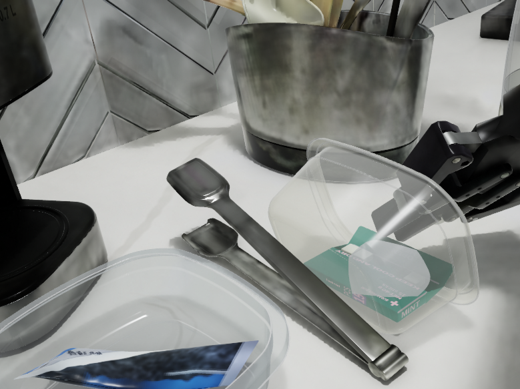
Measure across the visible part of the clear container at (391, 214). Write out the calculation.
Actual size: about 14.8 cm
Edge pixels: (305, 163), (458, 305)
Size in pixels = sqrt((458 - 305)^2 + (305 - 163)^2) = 209 px
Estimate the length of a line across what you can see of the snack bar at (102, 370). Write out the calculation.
Actual size: about 13.3 cm
Edge pixels: (22, 374), (242, 365)
Size in pixels = sqrt((242 - 22)^2 + (374 - 365)^2) = 220 px
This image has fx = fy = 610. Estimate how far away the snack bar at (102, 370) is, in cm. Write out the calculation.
Depth = focal length * actual size / size in pixels = 610 * 13.3 / 220 = 36.9 cm
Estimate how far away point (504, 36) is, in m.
0.93
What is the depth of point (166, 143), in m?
0.73
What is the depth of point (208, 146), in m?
0.71
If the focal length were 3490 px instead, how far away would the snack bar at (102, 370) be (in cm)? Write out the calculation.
Depth = focal length * actual size / size in pixels = 3490 * 13.3 / 220 = 211.0 cm
